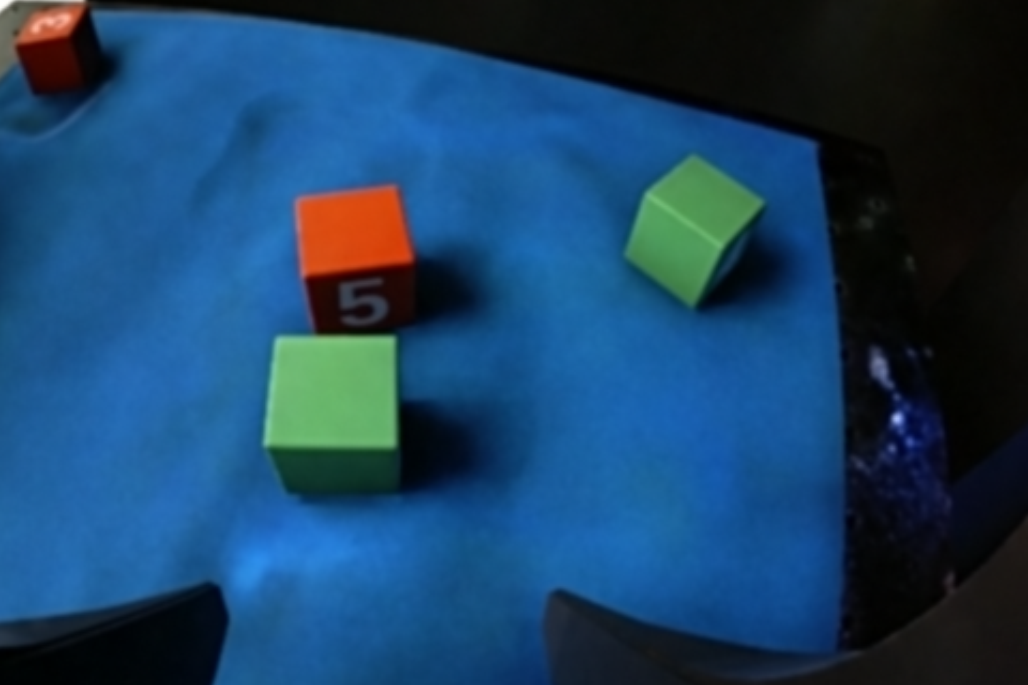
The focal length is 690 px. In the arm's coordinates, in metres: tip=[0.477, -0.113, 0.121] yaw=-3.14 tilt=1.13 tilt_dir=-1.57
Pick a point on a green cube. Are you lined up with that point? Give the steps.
Green cube: at (313, 422)
Spot straight below the gripper: (389, 635)
Error right in the picture ≈ -0.016 m
Error up in the picture ≈ 0.041 m
Picture right, in the arm's axes = (cos(yaw), sin(yaw)) = (cos(-3.14), sin(-3.14)) = (-1.000, -0.002)
Picture up, in the arm's axes = (-sin(yaw), cos(yaw)) = (0.002, -1.000)
Move = error right × picture right + error up × picture up = -0.016 × (-1.000, -0.002) + 0.041 × (0.002, -1.000) = (0.016, -0.041) m
Target = tip + move = (0.477, -0.113) + (0.016, -0.041) = (0.493, -0.154) m
Length of the move = √(0.016² + (-0.041)²) = 0.044 m
Lined up (within 0.02 m)? 0.044 ≥ 0.02, so no
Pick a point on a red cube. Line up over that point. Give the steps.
Red cube: at (356, 281)
Spot straight below the gripper: (389, 635)
Error right in the picture ≈ -0.010 m
Error up in the picture ≈ 0.085 m
Picture right, in the arm's axes = (cos(yaw), sin(yaw)) = (cos(-3.14), sin(-3.14)) = (-1.000, -0.002)
Picture up, in the arm's axes = (-sin(yaw), cos(yaw)) = (0.002, -1.000)
Move = error right × picture right + error up × picture up = -0.010 × (-1.000, -0.002) + 0.085 × (0.002, -1.000) = (0.010, -0.085) m
Target = tip + move = (0.477, -0.113) + (0.010, -0.085) = (0.487, -0.198) m
Length of the move = √(0.010² + (-0.085)²) = 0.086 m
Lined up before moving (within 0.02 m)? 0.086 ≥ 0.02, so no
